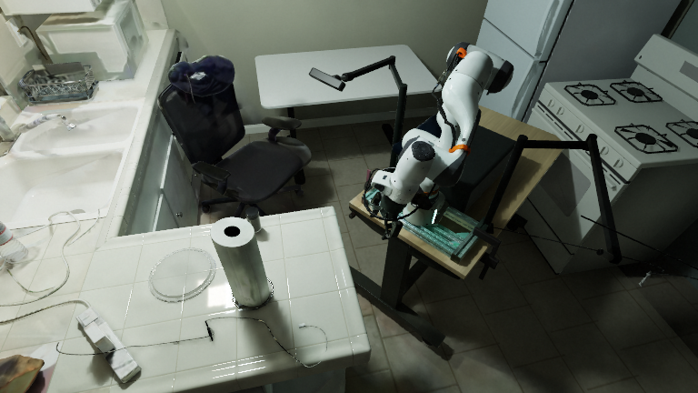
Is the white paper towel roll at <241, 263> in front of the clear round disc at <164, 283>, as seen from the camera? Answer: Yes
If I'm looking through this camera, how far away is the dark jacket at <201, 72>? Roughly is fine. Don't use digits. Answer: One hundred ninety centimetres
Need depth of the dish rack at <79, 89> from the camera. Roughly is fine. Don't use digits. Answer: One hundred eighty-nine centimetres
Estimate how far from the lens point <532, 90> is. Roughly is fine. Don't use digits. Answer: Two hundred twenty-eight centimetres
